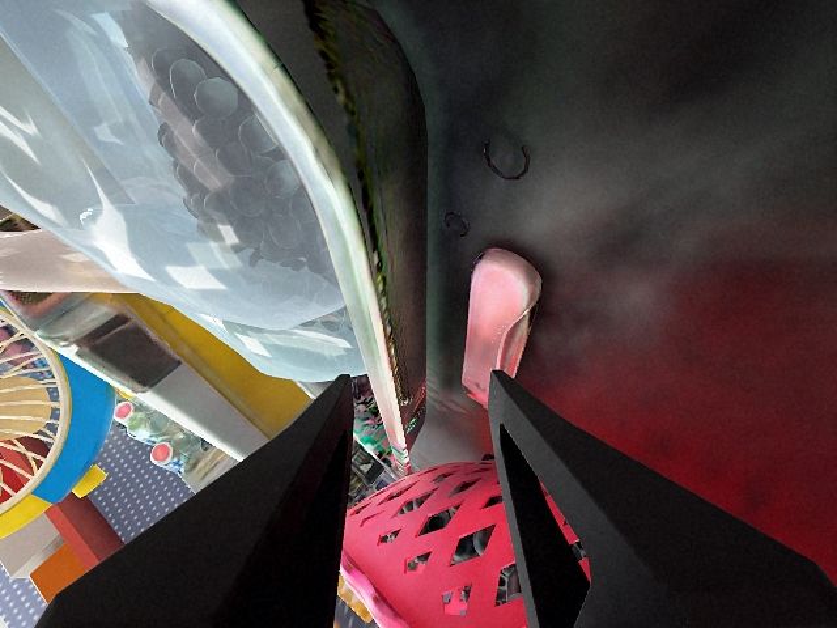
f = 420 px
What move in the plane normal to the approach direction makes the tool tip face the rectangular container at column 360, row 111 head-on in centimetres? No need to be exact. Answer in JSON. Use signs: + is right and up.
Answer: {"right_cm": -1, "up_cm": 7}
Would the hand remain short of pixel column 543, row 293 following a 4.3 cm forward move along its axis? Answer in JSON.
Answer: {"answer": false}
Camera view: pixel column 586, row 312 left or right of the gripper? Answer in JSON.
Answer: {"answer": "right"}
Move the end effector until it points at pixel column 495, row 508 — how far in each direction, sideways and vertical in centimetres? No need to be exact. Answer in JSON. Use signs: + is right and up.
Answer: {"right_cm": 3, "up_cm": -8}
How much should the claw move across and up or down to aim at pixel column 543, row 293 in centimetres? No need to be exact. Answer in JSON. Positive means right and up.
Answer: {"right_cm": 4, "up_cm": 2}
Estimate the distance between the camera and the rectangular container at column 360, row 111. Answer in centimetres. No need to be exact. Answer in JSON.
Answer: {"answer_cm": 9}
